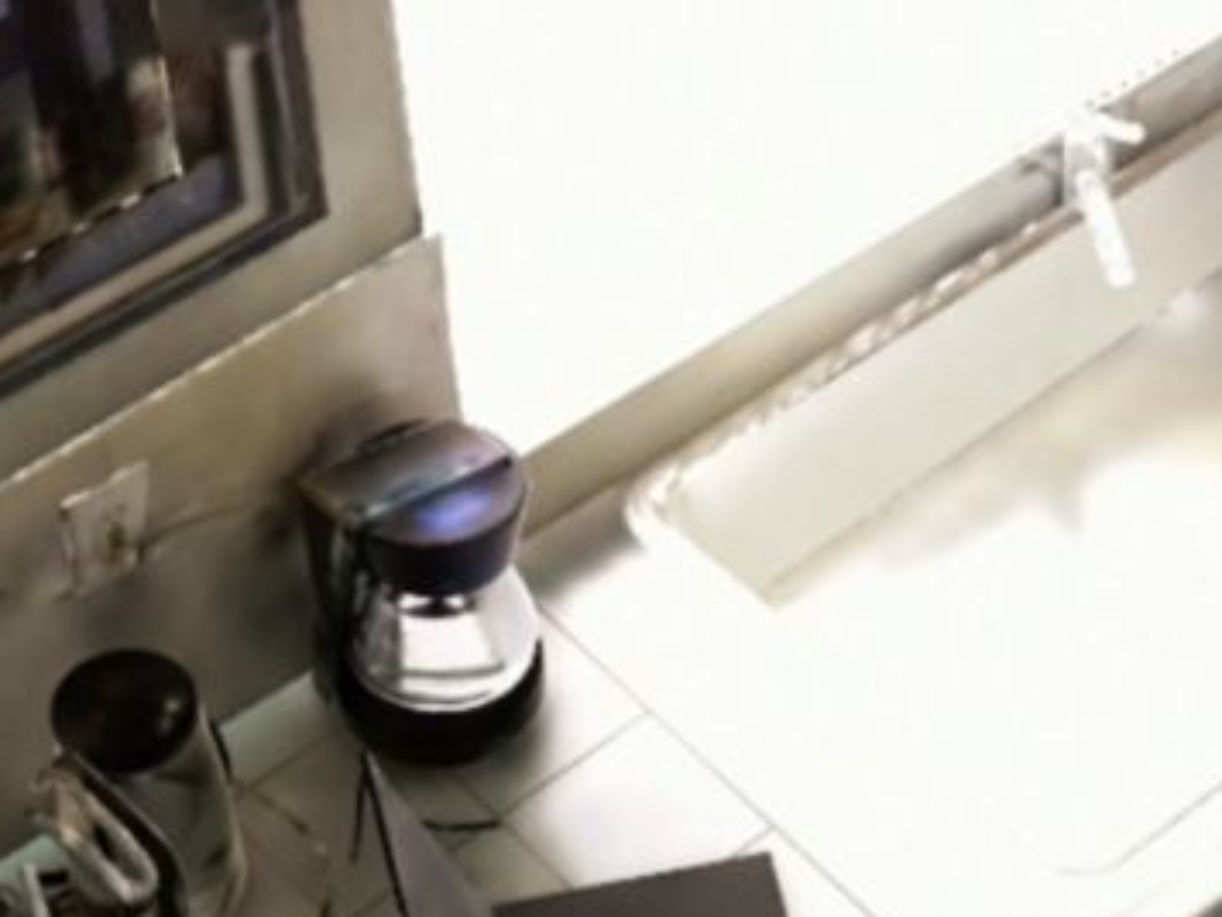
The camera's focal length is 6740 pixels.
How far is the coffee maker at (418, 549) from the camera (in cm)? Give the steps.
Real size ~ 27.5 cm
Opposite edges: (407, 422), (437, 768)
Apparent size = sqrt((437 - 407)**2 + (768 - 422)**2) = 347 px
Depth = focal length * real size / apparent size = 6740 * 27.5 / 347 = 534.1 cm
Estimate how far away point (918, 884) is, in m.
5.018
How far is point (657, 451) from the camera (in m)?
5.302
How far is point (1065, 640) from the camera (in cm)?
539.8
